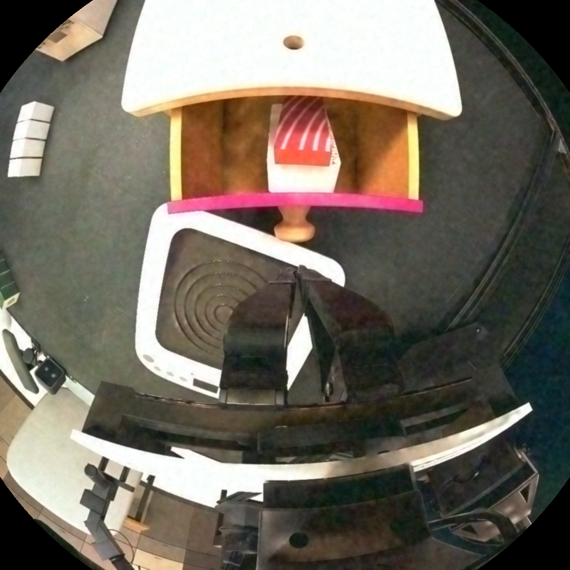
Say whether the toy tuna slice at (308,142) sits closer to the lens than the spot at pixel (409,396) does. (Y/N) N
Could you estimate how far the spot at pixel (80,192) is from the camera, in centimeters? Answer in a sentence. The camera sees the spot at pixel (80,192) at a depth of 16.9cm.
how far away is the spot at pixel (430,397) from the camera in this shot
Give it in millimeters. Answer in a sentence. The spot at pixel (430,397) is at a depth of 58mm.
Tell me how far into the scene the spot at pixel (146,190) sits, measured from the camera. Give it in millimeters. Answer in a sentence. From the lens, the spot at pixel (146,190) is about 175mm away.
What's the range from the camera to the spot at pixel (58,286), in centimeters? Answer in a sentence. The distance between the lens and the spot at pixel (58,286) is 20.4cm.
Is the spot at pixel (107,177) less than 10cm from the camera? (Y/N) N
